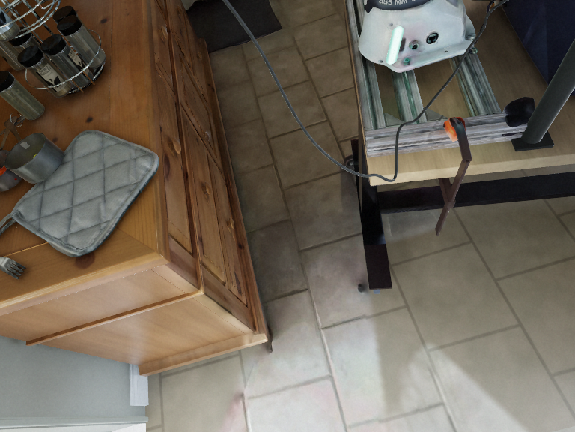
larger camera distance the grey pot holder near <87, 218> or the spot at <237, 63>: the spot at <237, 63>
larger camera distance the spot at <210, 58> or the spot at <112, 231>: the spot at <210, 58>
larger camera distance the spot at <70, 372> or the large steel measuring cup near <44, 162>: the spot at <70, 372>
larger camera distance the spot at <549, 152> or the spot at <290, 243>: the spot at <290, 243>
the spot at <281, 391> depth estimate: 1198 millimetres
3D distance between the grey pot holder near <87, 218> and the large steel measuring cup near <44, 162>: 150 millimetres
